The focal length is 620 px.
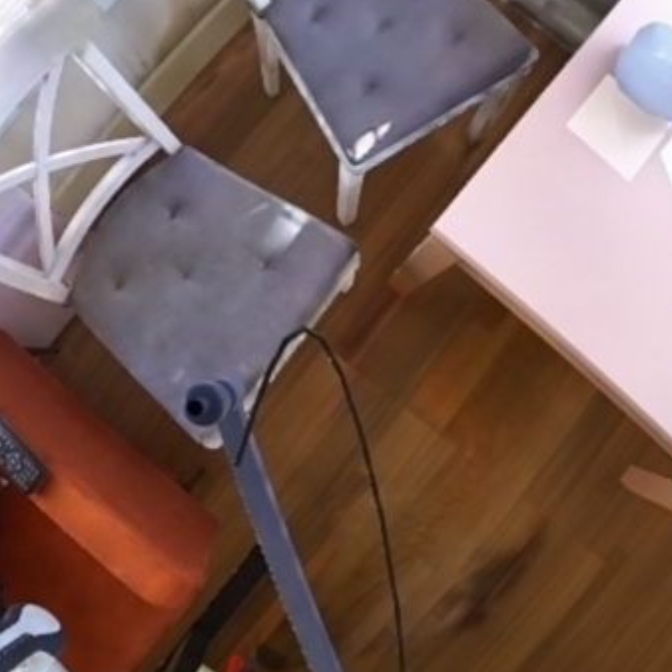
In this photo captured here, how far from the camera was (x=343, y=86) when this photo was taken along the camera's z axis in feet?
3.407

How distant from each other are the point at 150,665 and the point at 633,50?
5.907 ft

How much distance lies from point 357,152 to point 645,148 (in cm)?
47.8

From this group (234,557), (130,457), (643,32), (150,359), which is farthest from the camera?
(234,557)

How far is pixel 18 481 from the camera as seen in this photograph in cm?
82.3

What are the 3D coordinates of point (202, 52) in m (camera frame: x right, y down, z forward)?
(-0.348, -0.732, 1.463)

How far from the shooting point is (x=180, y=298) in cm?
103.5

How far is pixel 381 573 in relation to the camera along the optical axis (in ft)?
5.033

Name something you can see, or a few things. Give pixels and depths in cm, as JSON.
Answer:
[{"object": "remote control", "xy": [26, 479], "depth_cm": 82.4}, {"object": "white chair", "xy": [76, 8], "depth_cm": 64.9}, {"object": "gray seat cushion", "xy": [162, 312], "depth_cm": 103.2}]

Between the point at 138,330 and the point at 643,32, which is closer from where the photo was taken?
the point at 643,32

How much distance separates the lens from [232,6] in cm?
140.5

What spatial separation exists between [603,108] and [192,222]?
0.693 meters

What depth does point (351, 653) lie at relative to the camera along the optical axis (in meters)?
1.530

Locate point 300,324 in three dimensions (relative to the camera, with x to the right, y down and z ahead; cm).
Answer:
(-6.1, -2.0, 105.0)

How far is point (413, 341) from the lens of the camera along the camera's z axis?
1.542 metres

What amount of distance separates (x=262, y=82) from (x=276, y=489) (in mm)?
1059

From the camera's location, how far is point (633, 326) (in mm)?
806

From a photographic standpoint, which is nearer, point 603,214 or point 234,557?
point 603,214
